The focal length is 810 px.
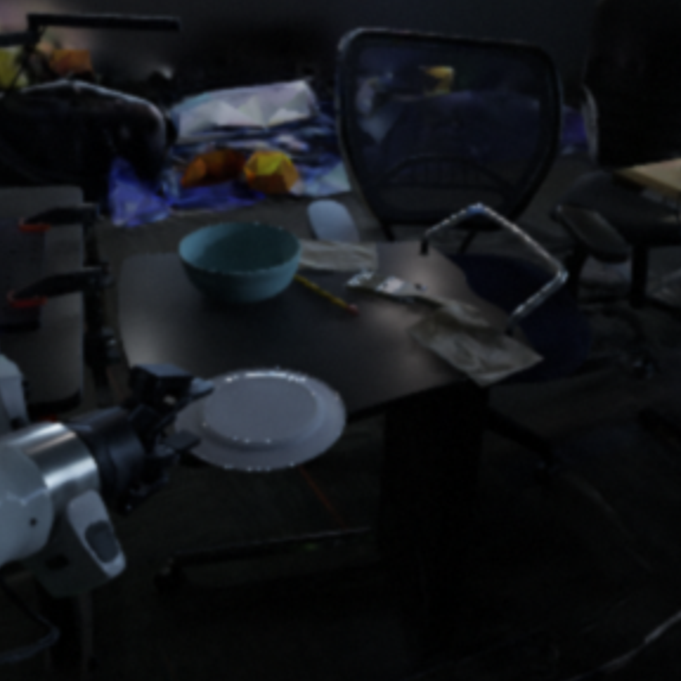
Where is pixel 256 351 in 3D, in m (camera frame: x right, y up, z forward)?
(-0.105, -0.013, 1.059)

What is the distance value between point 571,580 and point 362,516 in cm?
46.3

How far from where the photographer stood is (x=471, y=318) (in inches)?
43.42

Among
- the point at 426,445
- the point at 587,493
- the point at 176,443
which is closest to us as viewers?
the point at 176,443

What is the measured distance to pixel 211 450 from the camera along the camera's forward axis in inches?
34.65

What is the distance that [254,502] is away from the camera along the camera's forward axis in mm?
1832

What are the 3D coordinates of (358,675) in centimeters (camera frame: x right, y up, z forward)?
(3.6, -59.2, 146.2)

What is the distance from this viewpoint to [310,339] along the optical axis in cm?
108.7

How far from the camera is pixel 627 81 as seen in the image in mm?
2292

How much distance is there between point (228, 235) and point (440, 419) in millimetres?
424

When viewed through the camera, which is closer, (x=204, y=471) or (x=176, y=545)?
(x=176, y=545)

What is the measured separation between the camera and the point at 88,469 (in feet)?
2.046

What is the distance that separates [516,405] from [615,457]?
30.3 cm

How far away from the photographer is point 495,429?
1886 mm

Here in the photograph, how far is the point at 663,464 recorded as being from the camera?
195.7 cm

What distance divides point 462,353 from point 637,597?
2.859 ft

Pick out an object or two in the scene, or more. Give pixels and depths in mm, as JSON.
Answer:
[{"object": "beige crumpled sheet", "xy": [469, 351], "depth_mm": 1049}, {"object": "office chair", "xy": [431, 121], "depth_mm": 1839}, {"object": "teal bowl", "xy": [244, 251], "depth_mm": 1249}, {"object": "paintbrush", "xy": [388, 289], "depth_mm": 1184}]

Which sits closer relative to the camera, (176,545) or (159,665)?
(159,665)
